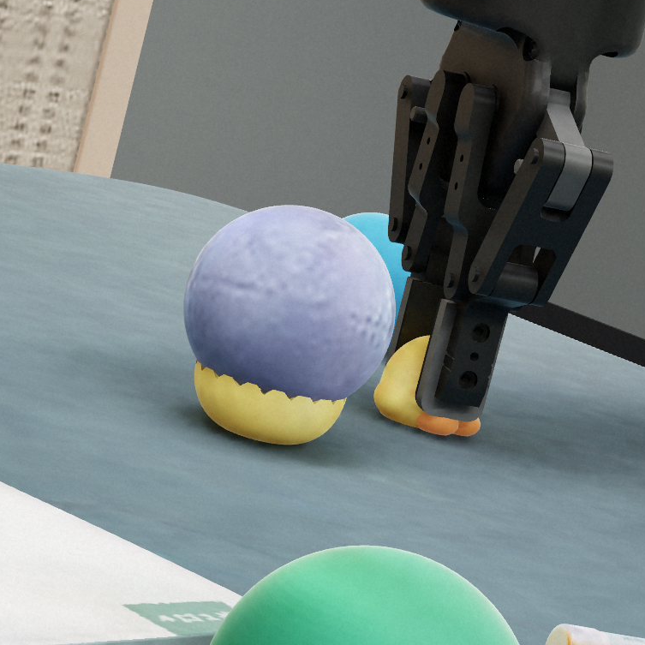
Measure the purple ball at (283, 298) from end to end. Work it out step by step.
Actual span ≈ 6.3 cm
Edges: (188, 276), (393, 325)
Apparent span = √((393 − 188)² + (325 − 276)²) = 211 px
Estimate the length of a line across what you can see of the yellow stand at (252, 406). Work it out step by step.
Actual span ≈ 4.2 cm
Edges: (196, 393), (331, 426)
Apparent span = √((331 − 196)² + (426 − 393)²) = 139 px
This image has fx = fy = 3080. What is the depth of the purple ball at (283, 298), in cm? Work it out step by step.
Distance from the camera = focal length × actual span / apparent span = 3080 × 6.3 / 211 = 92.0 cm
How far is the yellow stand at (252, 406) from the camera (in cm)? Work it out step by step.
Distance from the camera = focal length × actual span / apparent span = 3080 × 4.2 / 139 = 93.1 cm
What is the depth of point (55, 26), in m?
2.020
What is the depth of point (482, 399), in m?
1.001
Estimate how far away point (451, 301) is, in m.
0.992
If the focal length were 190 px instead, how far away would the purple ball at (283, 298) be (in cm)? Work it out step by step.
Distance from the camera = focal length × actual span / apparent span = 190 × 6.3 / 211 = 5.7 cm
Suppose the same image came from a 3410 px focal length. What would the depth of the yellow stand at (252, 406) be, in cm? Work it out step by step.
Distance from the camera = focal length × actual span / apparent span = 3410 × 4.2 / 139 = 103.0 cm
